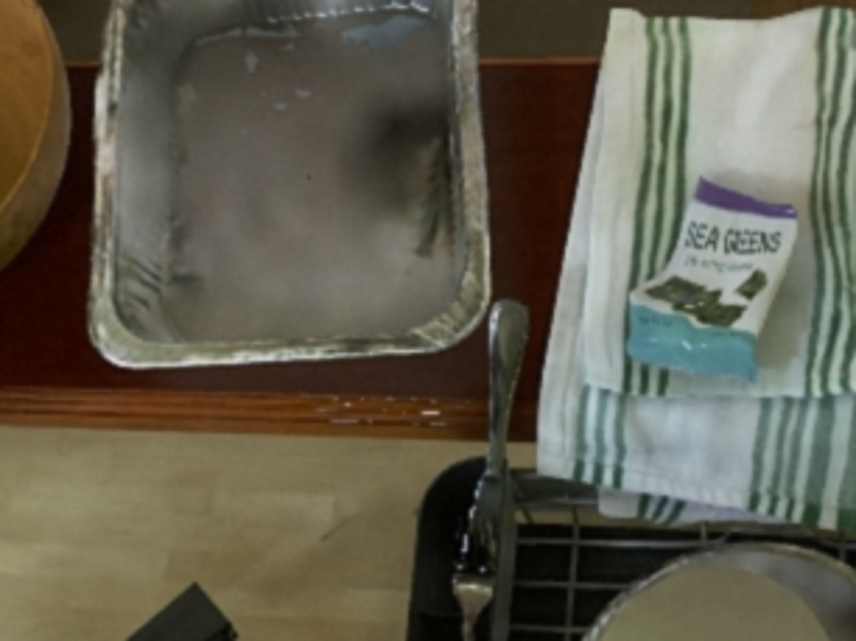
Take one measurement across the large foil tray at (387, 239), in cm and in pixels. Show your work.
Actual size: about 26.8 cm
Opposite edges: (92, 142), (483, 131)
Size in pixels = sqrt((483 - 92)^2 + (142 - 131)^2) = 391 px
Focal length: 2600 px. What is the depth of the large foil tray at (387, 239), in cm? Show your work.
Depth = focal length * actual size / size in pixels = 2600 * 26.8 / 391 = 178.2 cm
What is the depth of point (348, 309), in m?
1.715
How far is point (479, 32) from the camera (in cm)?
307.0
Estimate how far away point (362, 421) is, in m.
1.696
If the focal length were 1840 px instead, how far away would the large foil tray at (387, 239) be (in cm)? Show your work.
Depth = focal length * actual size / size in pixels = 1840 * 26.8 / 391 = 126.1 cm
